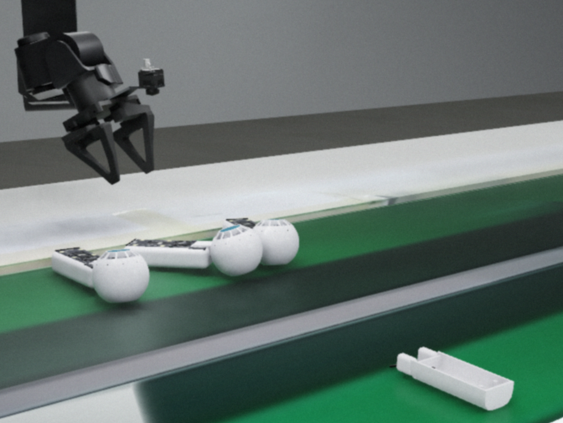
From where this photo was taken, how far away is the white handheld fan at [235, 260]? 1.38m.
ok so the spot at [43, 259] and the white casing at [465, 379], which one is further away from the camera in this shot The spot at [43, 259].
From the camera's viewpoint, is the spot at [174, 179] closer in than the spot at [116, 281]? No.
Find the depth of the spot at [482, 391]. 1.04m.
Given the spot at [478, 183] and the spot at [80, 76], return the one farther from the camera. The spot at [478, 183].
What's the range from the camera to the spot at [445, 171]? 2.09m.
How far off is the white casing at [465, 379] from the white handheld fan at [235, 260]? 0.38m.
